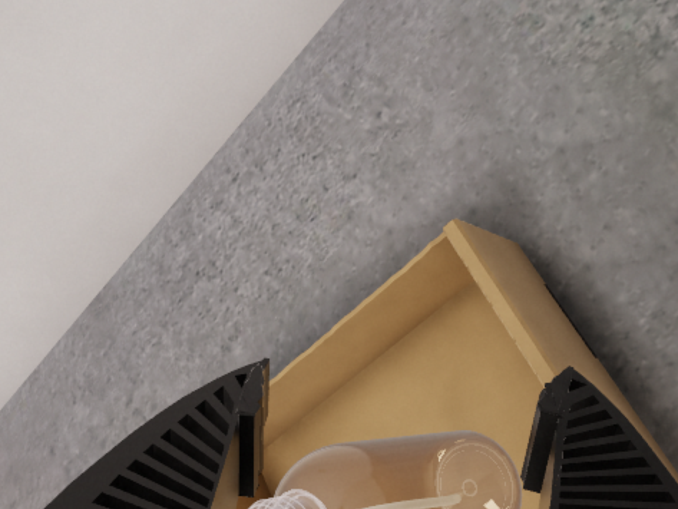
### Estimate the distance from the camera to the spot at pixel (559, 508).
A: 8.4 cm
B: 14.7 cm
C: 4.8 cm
A

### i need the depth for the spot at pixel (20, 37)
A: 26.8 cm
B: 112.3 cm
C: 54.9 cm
A

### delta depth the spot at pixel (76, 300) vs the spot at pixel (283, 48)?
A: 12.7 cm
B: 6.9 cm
B

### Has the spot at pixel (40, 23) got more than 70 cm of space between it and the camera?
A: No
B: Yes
A

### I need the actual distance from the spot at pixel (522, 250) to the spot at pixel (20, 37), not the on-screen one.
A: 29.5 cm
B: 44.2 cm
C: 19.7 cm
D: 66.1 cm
C

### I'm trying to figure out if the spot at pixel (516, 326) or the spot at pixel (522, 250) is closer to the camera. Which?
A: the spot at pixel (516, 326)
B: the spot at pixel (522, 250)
A

